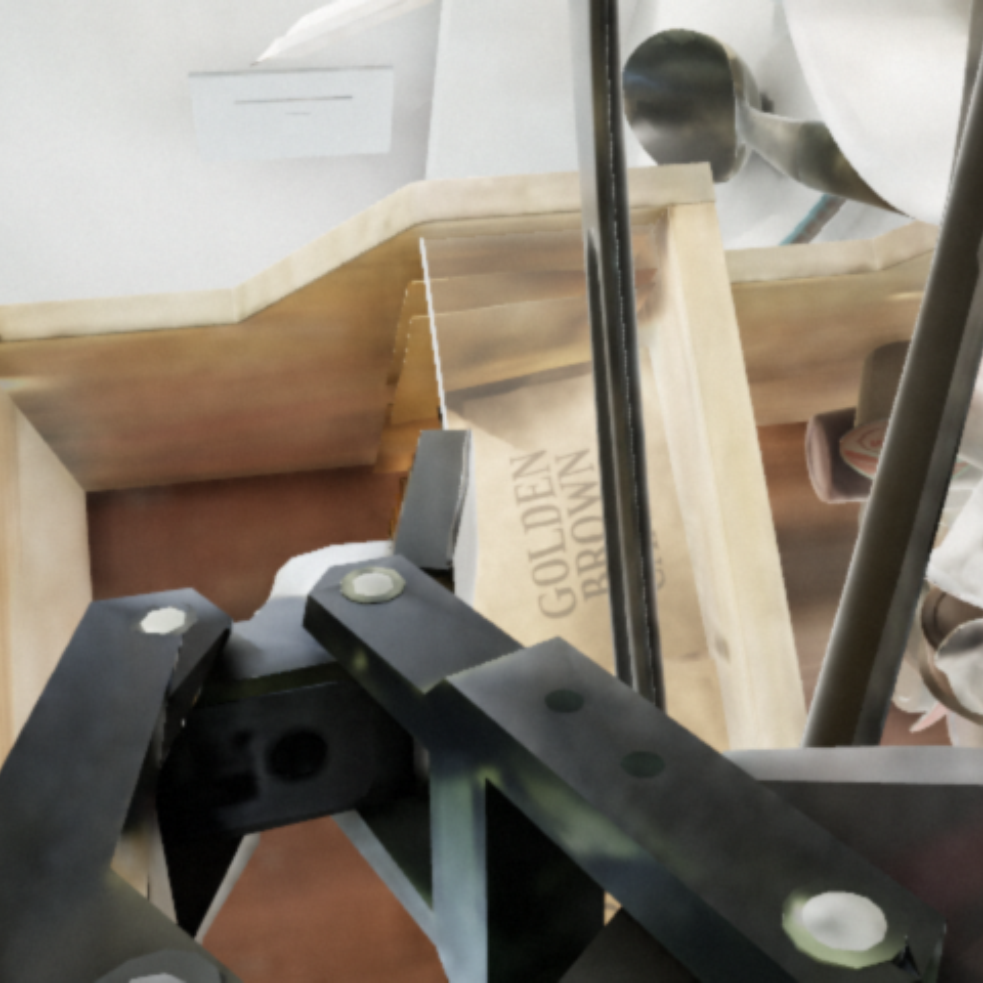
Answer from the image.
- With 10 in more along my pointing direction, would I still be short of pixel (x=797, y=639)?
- no
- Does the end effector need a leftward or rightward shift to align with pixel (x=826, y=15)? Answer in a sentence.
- To grasp pixel (x=826, y=15), the jaws have to slide right.
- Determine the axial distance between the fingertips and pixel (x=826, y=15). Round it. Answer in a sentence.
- The approach-axis offset between the TCP and pixel (x=826, y=15) is 5 cm.
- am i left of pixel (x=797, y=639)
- yes
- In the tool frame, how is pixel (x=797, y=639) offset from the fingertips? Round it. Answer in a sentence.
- The hand-frame displacement from the fingertips to pixel (x=797, y=639) is 5 cm right, 14 cm down and 17 cm forward.
